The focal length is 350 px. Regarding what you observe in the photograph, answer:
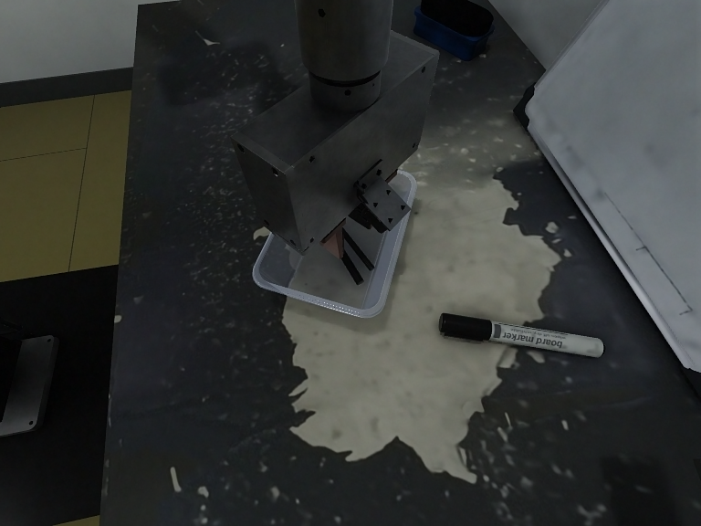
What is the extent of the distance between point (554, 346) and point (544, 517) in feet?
0.438

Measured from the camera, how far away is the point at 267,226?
0.831ft

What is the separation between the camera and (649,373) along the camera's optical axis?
0.319m

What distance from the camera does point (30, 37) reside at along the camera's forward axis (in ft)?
4.527

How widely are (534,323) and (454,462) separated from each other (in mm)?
152

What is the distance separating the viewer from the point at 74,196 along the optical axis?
1333mm

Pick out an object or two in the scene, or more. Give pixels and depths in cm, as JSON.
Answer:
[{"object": "white marker", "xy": [498, 332], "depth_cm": 31.6}, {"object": "board eraser", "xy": [462, 40], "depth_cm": 51.9}]

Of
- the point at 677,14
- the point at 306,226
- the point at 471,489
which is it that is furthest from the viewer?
the point at 677,14

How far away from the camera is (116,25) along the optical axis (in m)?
1.413

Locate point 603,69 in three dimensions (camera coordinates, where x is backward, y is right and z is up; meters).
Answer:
(-0.371, 0.271, 0.207)

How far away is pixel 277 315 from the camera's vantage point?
33.8 cm

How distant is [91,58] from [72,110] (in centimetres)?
24.6

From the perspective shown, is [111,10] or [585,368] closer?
[585,368]

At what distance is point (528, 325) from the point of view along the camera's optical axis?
13.34 inches

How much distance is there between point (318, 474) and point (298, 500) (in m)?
0.023

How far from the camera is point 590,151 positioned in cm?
38.8

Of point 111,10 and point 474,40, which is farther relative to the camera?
point 111,10

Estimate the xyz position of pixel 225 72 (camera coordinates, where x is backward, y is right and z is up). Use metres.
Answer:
(-0.516, -0.185, 0.283)
